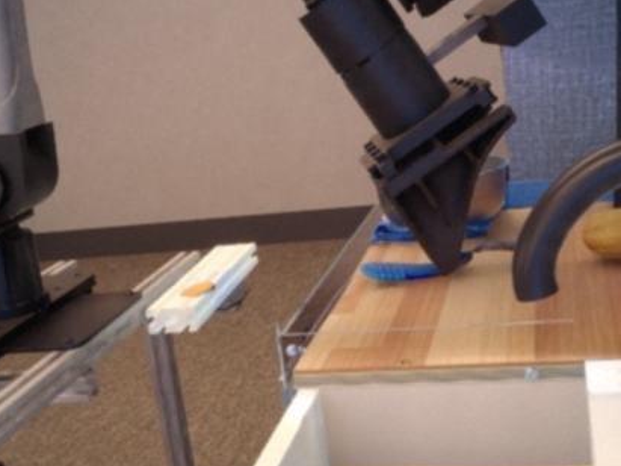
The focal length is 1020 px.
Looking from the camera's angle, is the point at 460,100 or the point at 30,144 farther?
the point at 30,144

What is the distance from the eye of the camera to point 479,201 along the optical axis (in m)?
0.83

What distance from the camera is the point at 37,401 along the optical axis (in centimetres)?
65.1

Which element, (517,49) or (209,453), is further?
(209,453)

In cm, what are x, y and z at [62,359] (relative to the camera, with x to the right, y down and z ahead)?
(-16.9, 8.6, 68.5)

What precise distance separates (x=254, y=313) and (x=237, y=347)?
0.25 metres

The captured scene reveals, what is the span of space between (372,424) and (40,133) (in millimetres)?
356

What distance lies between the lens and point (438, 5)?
0.68 metres

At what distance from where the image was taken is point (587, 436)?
55.6 cm

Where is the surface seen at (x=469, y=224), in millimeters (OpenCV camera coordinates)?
(129, -7, 837)

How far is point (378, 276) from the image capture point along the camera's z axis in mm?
730

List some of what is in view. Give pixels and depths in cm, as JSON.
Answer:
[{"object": "blue handled spoon", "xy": [384, 270], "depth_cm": 73.0}]

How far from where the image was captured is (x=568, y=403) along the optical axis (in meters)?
0.55

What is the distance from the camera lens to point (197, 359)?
2253mm

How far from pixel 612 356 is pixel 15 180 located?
0.42m

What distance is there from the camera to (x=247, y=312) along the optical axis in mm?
2563

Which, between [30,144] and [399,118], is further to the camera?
[30,144]

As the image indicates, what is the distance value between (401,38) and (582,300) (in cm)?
20.7
